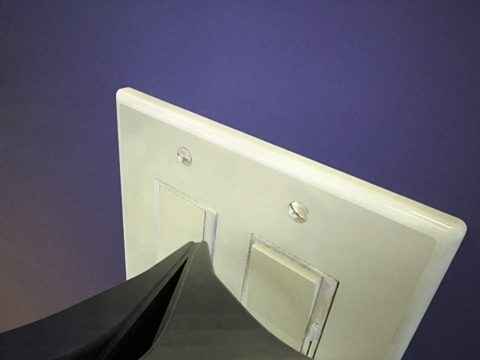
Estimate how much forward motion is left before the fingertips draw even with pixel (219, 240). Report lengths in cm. 1.3cm.
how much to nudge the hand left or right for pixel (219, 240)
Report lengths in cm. 0.6cm to the right.
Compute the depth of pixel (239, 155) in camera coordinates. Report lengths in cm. 11.4cm.
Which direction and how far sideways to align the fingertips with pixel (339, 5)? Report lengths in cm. 3.7cm to the right.
